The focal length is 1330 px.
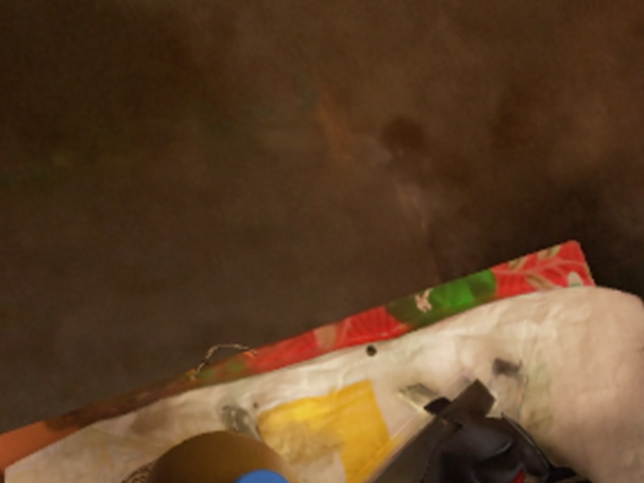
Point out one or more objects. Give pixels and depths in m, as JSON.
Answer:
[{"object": "dark rag", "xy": [484, 456], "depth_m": 0.912}, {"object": "long dark metal bar", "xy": [413, 450], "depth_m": 0.916}]

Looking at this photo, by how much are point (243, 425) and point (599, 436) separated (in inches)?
10.44

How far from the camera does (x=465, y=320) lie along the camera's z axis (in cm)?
95.5

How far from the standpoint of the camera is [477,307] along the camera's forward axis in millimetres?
958

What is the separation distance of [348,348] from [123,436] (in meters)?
0.166

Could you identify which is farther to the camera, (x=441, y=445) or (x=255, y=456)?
(x=441, y=445)

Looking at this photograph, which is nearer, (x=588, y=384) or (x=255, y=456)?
(x=255, y=456)

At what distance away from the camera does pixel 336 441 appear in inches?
35.92

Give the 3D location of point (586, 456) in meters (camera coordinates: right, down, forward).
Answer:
(0.190, 0.155, 0.958)

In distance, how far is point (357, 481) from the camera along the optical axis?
909 mm

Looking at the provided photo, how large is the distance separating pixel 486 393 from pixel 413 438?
65 mm

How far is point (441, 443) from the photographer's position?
917 millimetres

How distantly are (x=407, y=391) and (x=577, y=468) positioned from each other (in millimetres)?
137

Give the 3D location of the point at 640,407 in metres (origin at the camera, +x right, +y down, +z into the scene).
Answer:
(0.234, 0.122, 0.979)

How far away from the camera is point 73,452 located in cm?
86.4

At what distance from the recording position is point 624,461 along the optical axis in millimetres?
965

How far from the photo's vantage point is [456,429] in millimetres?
930

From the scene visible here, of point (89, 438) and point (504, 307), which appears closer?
point (89, 438)
